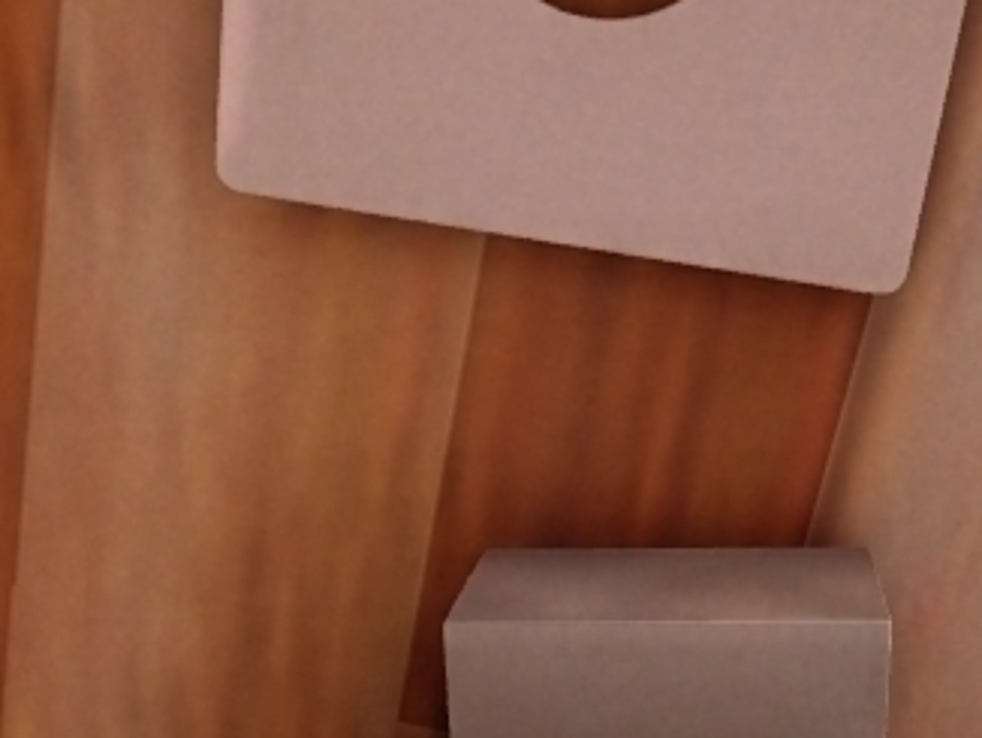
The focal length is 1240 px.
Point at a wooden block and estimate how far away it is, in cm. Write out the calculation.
Pixel: (691, 131)
Edges: (220, 75), (942, 109)
Size in the image = sqrt((942 - 220)^2 + (109 - 75)^2) = 723 px
Actual size: about 4.4 cm
Distance from the camera = focal length * actual size / size in the image = 1240 * 4.4 / 723 = 7.5 cm
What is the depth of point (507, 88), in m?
0.075
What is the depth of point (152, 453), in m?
0.092
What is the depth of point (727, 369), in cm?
9.0
